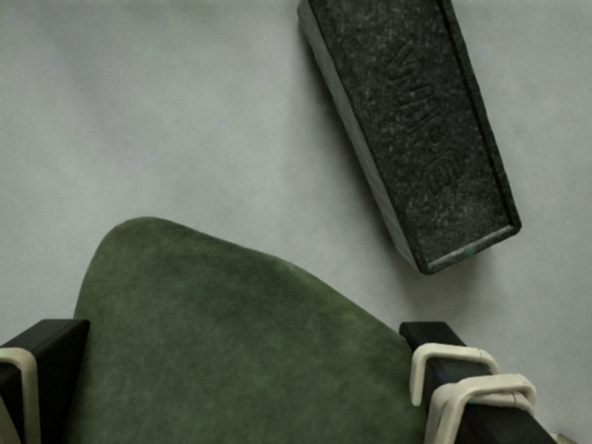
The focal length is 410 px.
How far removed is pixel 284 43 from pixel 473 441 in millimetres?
171

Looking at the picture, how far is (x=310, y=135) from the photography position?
189 millimetres

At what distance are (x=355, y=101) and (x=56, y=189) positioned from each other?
0.136 m

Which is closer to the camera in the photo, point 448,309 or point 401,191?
point 401,191

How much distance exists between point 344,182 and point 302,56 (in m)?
0.059

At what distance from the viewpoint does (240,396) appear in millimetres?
55

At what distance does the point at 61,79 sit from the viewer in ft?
0.565

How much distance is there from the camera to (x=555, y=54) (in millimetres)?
190

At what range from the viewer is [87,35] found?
0.169m

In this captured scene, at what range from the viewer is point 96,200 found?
0.187 m

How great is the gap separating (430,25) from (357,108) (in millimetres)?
40

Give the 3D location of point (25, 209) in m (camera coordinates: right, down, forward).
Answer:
(-0.121, -0.006, 0.185)

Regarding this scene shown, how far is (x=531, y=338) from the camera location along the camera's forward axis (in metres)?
0.231

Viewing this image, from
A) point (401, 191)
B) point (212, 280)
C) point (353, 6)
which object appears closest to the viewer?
point (212, 280)

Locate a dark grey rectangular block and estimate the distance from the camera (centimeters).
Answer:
[422,182], 16.9 centimeters

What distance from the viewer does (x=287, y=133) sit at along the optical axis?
0.188 m

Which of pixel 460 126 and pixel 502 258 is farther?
pixel 502 258

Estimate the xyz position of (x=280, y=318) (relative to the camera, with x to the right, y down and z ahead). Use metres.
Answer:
(-0.002, 0.014, 0.062)
